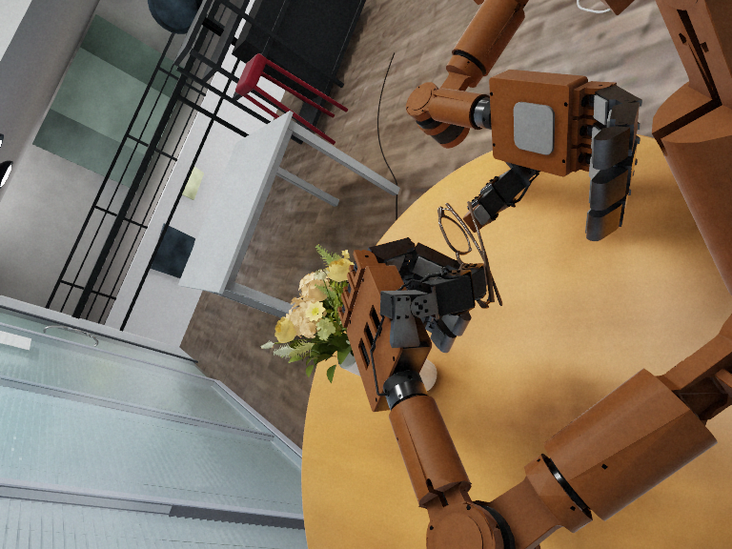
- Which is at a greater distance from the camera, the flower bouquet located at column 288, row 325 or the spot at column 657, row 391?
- The flower bouquet located at column 288, row 325.
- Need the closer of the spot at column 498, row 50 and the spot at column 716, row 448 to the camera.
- The spot at column 716, row 448.
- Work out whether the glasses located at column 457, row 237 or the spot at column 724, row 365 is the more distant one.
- The glasses located at column 457, row 237.
